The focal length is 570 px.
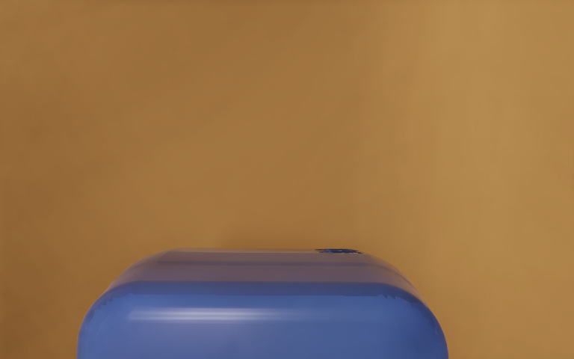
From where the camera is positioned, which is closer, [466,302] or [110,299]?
[110,299]

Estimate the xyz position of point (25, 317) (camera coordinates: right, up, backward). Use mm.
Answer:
(-67, -35, -147)

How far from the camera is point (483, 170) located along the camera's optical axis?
155 millimetres

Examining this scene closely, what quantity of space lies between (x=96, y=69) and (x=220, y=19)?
3.6 cm

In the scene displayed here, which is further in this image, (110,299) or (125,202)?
(125,202)

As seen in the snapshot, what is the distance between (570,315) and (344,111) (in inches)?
3.21

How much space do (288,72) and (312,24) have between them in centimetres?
1.5

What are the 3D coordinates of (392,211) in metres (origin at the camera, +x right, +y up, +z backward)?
(0.028, -0.008, -0.153)

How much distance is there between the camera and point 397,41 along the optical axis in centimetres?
15.5

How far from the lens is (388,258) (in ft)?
0.500

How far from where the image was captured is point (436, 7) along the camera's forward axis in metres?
0.156

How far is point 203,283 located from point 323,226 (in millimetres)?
92

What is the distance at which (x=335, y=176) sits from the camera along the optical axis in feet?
0.501

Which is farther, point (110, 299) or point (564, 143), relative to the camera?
point (564, 143)

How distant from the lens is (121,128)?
151mm

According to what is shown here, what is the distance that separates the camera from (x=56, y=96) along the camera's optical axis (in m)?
0.150

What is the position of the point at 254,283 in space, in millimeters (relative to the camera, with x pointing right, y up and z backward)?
(-4, -11, -62)

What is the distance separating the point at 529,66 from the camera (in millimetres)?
157

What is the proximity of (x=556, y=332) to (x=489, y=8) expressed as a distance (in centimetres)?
8.9

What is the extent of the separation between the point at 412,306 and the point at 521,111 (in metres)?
0.112

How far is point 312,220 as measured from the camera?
152 millimetres
